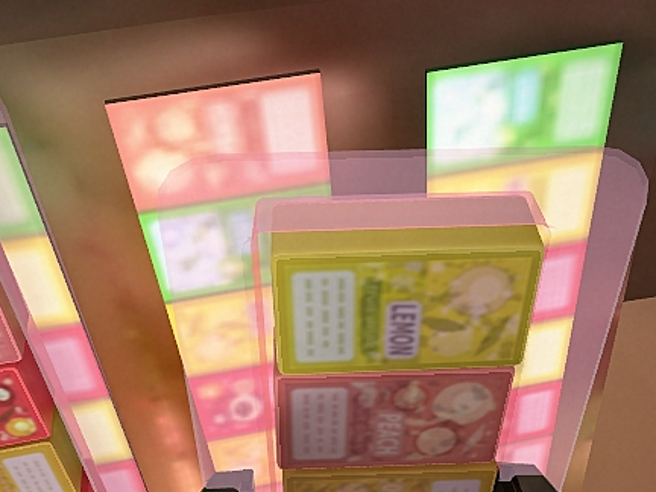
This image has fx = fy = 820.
Can you see whether the point at x=585, y=108 or the point at x=179, y=375 is farther from the camera?
point at x=179, y=375
Which one is less deep in the scene, the filled translucent pink tray at pixel x=346, y=275 or the point at x=646, y=145?
filled translucent pink tray at pixel x=346, y=275
Can you tell how far the point at x=635, y=29 is from the camera, in centimeters? Round it.
10
What distance separates the point at x=237, y=64 from the camera, in centimeters? Round it.
9
How far is the point at x=404, y=421 from me, looking through this camera, in centimeters? Round it.
9
What is the depth value of the point at x=365, y=413, in centimeters? Round it.
9
Between the filled translucent pink tray at pixel x=346, y=275 and the point at x=237, y=64, what's the distance, in centimeters? Round it.
3
Estimate the distance that separates the point at x=635, y=29 and the point at x=179, y=375. Answer in centimeters. Round it.
8
